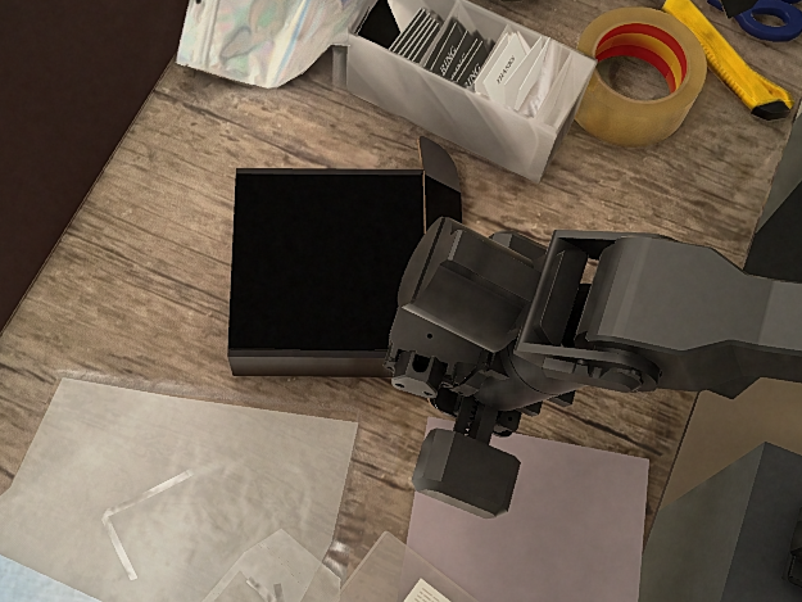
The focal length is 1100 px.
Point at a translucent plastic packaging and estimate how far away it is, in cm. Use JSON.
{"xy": [34, 525], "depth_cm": 81.8}
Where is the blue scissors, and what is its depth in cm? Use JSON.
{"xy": [771, 3], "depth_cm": 100.4}
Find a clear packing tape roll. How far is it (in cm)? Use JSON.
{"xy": [610, 116], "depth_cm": 92.8}
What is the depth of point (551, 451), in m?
0.861
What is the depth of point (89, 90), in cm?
90.6
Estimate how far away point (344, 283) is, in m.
0.860
